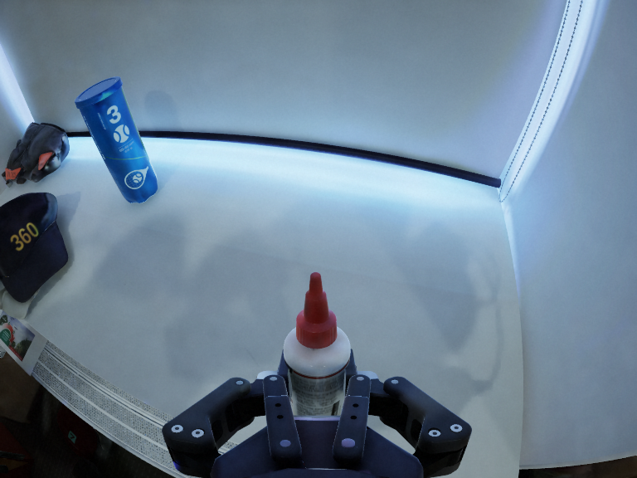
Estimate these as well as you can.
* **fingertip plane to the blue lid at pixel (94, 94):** 142 mm
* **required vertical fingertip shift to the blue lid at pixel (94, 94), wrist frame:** 270 mm up
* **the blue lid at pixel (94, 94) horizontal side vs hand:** left
